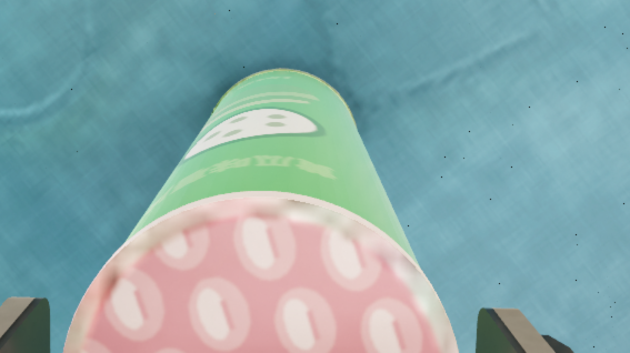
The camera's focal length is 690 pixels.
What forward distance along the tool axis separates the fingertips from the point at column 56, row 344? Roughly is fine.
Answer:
18 centimeters
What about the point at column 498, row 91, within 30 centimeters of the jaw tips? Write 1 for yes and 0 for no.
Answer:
1
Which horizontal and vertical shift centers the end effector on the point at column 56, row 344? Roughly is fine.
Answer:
Left: 10 centimeters, down: 9 centimeters
